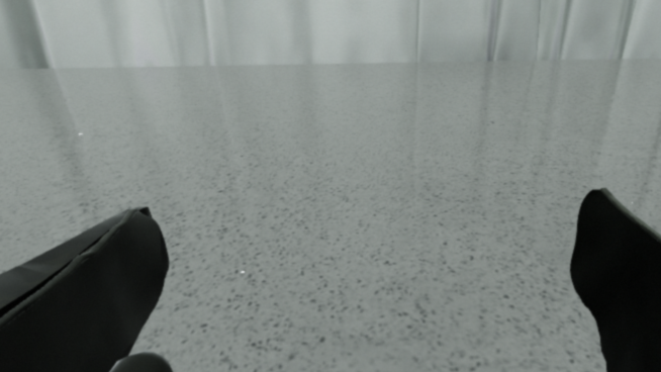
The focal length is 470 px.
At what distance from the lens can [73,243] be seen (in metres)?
0.09

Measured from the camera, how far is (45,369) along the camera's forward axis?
0.251 feet

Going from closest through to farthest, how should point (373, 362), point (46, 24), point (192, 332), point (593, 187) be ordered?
point (373, 362), point (192, 332), point (593, 187), point (46, 24)

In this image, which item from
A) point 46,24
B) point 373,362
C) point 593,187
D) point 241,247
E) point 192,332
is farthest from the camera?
point 46,24

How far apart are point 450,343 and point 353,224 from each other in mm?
110

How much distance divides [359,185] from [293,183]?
0.05 meters

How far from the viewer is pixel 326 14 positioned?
2.235 ft

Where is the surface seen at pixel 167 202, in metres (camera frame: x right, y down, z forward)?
(-0.114, 0.012, 0.339)

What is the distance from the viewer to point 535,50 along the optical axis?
688mm

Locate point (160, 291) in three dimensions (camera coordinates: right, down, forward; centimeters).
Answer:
(-4.0, 2.5, 11.5)

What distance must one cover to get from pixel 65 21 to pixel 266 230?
1.962 feet

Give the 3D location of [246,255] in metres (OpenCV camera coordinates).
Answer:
(-0.048, 0.041, 0.277)

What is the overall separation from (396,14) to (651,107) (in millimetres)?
354

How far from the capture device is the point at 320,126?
18.21 inches

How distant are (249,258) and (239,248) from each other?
13 millimetres

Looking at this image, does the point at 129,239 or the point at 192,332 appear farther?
the point at 192,332

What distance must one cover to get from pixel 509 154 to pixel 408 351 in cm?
23.6

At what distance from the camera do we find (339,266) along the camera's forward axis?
26.2 centimetres

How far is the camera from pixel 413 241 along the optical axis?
0.28 m

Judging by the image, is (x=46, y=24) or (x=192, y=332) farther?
(x=46, y=24)

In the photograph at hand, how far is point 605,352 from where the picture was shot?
0.336ft

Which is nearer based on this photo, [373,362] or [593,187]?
[373,362]

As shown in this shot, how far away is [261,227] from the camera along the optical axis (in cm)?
30.2
